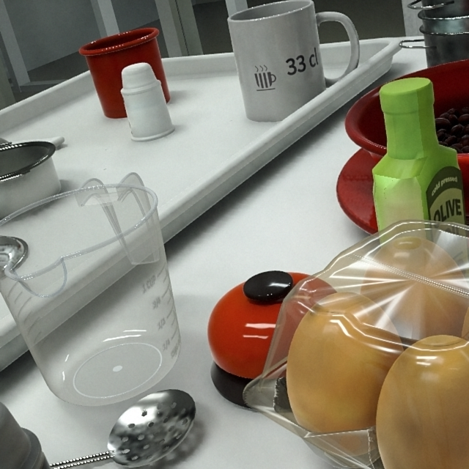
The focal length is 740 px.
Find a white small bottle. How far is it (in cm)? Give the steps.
Pixel: (146, 105)
Endpoints: (131, 65), (155, 139)
Apparent size = √((155 - 131)² + (139 - 65)²) = 78 px
Actual size ≈ 7.4 cm
Depth = focal length · actual size / apparent size = 740 · 7.4 / 78 = 70.2 cm
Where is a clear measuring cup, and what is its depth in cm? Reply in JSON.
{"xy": [76, 335], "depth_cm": 32.0}
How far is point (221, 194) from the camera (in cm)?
54.7
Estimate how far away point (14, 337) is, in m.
0.382
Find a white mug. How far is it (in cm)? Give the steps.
Pixel: (283, 78)
Endpoints: (236, 69), (359, 45)
Apparent size = √((359 - 236)² + (69 - 45)²) = 125 px
Actual size ≈ 12.2 cm
Depth = focal length · actual size / apparent size = 740 · 12.2 / 125 = 72.2 cm
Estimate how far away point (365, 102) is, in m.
0.482
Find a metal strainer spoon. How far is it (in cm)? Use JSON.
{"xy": [113, 445], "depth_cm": 31.9}
